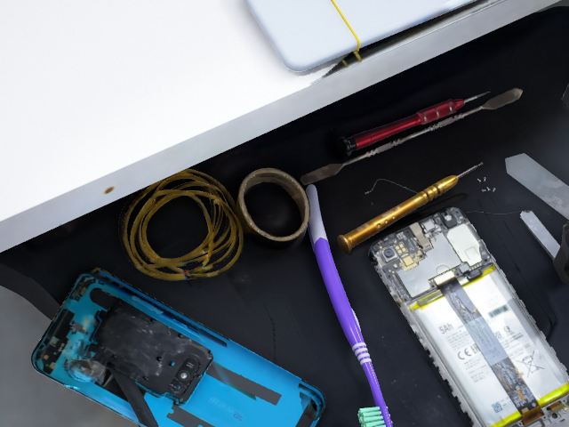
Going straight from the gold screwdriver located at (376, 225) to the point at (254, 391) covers 13.1 cm.
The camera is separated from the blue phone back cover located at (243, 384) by 78.0 cm.
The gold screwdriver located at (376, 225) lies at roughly 82.8 cm from the camera.
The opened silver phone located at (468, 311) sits 81.0 cm from the camera.
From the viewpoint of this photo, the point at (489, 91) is 89.4 cm away.
